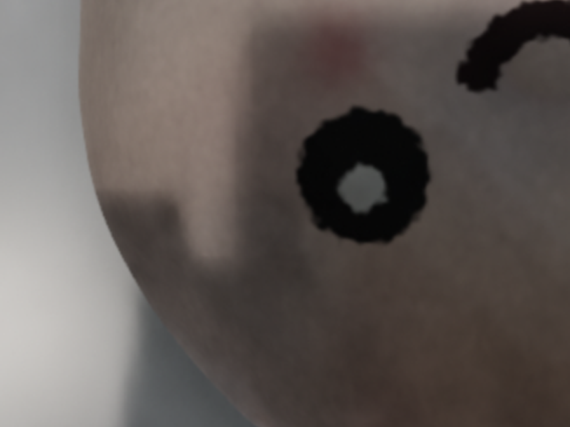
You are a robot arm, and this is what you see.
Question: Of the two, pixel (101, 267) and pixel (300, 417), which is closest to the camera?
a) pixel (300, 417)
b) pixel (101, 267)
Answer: a)

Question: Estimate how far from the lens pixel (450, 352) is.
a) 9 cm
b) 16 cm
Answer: a)

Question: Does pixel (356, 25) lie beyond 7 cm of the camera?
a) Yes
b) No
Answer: a)

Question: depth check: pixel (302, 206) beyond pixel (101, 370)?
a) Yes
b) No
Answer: b)

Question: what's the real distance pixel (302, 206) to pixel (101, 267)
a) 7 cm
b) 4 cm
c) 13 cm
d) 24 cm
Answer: a)

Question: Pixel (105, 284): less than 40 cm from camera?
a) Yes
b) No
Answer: a)

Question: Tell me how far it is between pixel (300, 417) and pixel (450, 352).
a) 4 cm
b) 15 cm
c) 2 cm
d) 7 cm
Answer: c)

